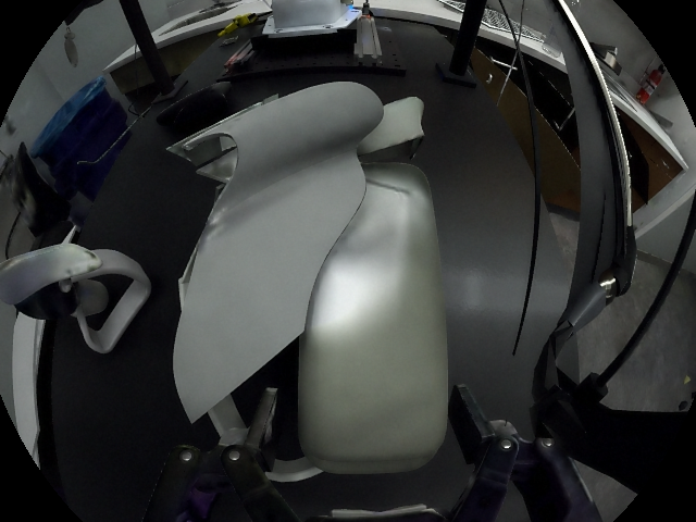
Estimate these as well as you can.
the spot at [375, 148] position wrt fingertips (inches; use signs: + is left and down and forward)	(+0, -5, +1)
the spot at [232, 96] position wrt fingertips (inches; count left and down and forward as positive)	(+7, -10, +9)
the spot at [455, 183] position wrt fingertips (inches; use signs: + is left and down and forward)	(-4, -4, +5)
